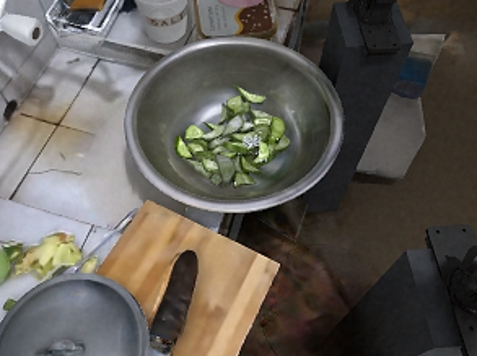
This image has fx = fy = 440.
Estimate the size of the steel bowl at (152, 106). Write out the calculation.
Real size ~ 34.2 cm
Edge pixels: (124, 124), (343, 124)
Size in pixels = 343 - 124 = 219 px
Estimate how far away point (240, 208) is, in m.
0.61
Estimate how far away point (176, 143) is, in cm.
77.0
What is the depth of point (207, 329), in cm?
61.6
